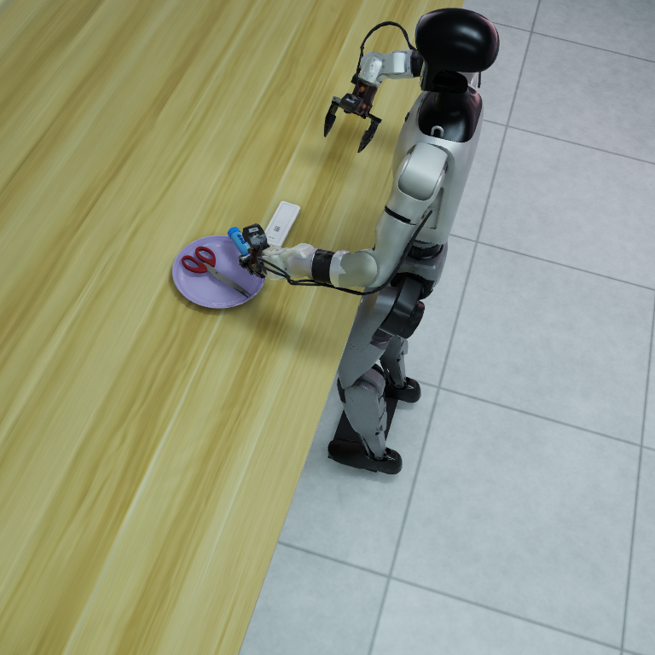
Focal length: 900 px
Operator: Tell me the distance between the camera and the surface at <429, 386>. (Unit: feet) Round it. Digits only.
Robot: 9
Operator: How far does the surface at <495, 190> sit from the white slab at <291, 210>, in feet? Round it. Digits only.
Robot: 4
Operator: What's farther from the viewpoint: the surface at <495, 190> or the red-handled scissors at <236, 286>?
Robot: surface at <495, 190>
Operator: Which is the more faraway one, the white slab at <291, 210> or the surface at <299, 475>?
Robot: white slab at <291, 210>
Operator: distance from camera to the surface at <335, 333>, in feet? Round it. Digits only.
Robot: 6
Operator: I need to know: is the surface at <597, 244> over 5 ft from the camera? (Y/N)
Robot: Y
